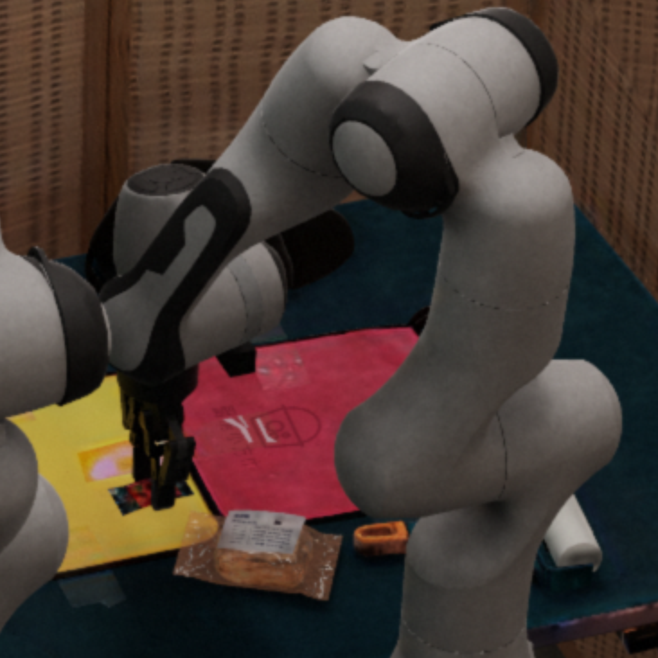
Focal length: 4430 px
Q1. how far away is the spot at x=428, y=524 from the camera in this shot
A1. 12.6 ft

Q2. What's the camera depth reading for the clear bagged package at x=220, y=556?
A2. 13.5 ft

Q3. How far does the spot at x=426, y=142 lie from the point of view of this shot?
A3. 11.6 ft

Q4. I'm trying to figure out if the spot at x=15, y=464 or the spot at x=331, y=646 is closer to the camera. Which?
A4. the spot at x=15, y=464

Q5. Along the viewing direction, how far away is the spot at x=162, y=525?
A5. 13.8 ft

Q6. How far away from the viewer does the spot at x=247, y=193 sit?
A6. 12.2 ft

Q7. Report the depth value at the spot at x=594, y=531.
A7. 13.9 ft

